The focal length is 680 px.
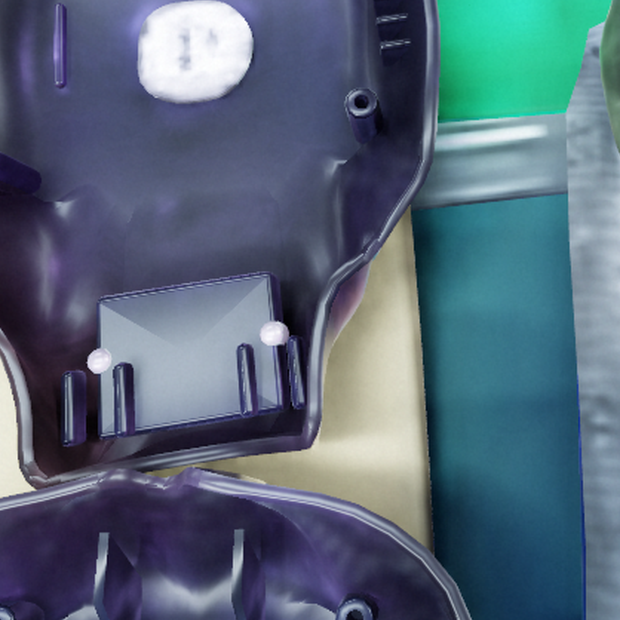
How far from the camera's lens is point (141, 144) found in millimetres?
131

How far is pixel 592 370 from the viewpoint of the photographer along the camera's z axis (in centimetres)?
9.9

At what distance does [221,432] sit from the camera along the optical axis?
11.6 centimetres

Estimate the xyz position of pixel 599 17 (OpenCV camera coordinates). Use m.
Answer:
(0.063, -0.063, 0.129)

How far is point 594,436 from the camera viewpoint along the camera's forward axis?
0.098m

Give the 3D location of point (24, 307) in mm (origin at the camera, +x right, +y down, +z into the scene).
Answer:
(-45, -2, 124)

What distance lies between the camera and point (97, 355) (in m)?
0.115

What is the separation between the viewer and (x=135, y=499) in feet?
0.372

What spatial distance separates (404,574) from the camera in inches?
3.97

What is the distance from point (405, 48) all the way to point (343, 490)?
3.06 inches

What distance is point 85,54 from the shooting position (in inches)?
5.31

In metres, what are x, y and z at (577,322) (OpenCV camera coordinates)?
(0.041, 0.002, 0.100)

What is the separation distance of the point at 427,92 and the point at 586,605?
0.076 metres

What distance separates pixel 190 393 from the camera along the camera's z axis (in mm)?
112
